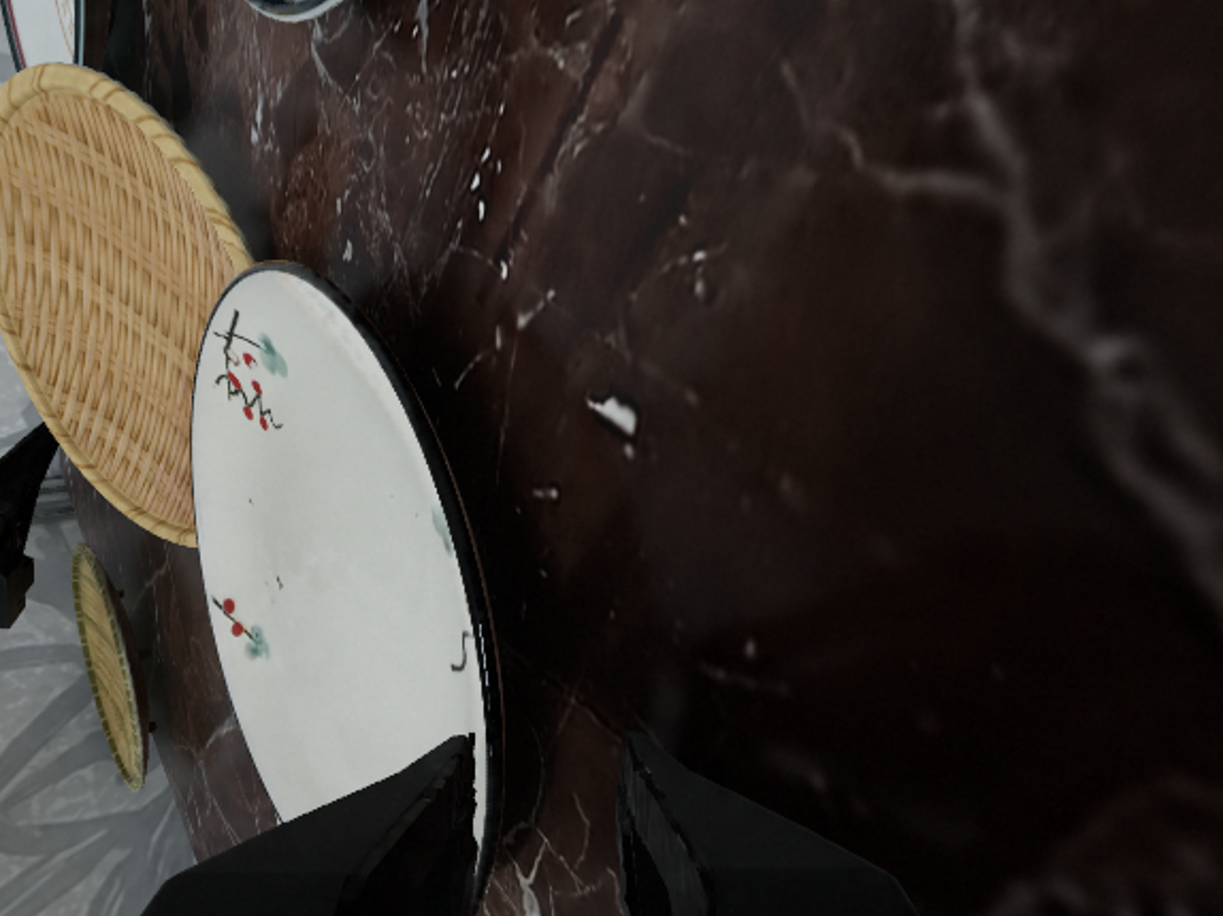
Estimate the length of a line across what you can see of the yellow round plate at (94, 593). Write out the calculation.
Physical size ≈ 14.8 cm
Opposite edges: (94, 553), (145, 775)
Size in pixels = sqrt((145 - 94)^2 + (775 - 553)^2) = 228 px
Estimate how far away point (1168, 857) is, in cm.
9.0
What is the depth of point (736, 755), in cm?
13.8
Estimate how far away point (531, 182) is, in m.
0.153
